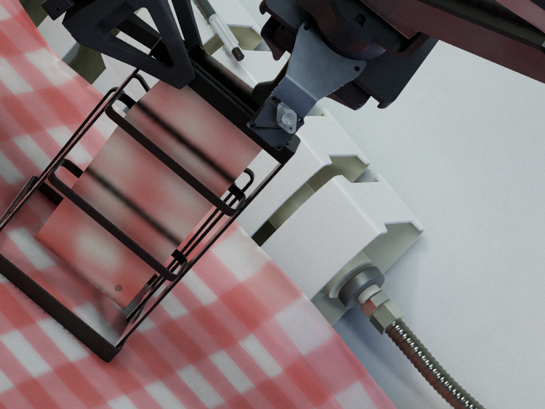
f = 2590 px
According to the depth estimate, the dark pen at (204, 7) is 202 centimetres from the camera.
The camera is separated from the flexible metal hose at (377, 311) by 197 centimetres.
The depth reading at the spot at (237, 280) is 198 centimetres.
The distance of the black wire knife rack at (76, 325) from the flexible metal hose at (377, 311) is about 29 centimetres.
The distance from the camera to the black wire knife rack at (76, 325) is 178 centimetres.
